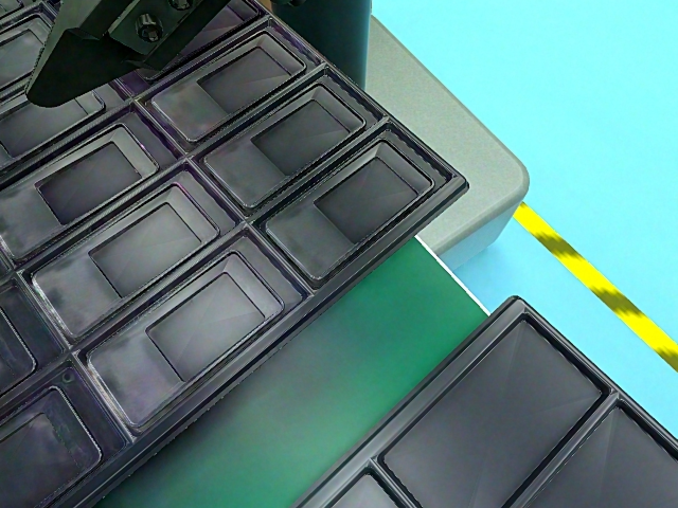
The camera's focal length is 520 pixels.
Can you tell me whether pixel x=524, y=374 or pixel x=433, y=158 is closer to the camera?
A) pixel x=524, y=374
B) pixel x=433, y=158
A)

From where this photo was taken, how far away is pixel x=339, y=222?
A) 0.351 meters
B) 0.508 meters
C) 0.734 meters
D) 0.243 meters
A)

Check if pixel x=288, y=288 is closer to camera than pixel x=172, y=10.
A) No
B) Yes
A)

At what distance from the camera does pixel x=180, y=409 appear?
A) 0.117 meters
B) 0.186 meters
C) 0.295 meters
C)

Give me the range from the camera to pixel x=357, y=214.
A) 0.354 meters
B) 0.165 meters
A)

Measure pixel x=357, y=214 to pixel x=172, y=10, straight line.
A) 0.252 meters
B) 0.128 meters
A)

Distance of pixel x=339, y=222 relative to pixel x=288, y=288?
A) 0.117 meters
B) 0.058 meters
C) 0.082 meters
B)

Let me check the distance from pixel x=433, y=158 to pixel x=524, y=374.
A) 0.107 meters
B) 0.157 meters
B)

